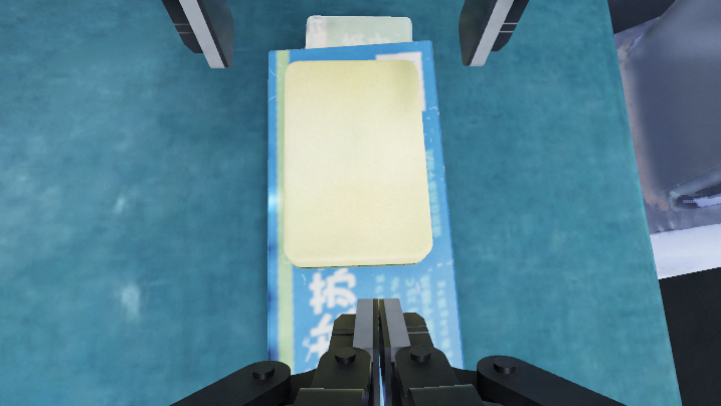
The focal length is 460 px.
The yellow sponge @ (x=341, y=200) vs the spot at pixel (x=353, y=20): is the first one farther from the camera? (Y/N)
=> N
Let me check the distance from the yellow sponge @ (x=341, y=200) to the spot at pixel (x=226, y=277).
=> 13cm or so.
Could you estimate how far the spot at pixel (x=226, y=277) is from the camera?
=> Somewhere near 32cm.
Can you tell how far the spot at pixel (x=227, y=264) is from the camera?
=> 32cm or so.
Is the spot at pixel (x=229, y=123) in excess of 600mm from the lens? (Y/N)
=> N
